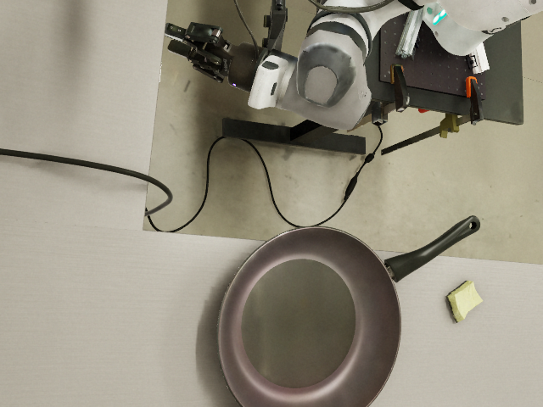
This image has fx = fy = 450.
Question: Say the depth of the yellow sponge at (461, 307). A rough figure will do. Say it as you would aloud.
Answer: Eighty-three centimetres

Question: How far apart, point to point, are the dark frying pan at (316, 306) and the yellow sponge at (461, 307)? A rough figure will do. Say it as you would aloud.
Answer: Thirty centimetres

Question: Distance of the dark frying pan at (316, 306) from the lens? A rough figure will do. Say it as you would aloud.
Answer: Seventy-four centimetres

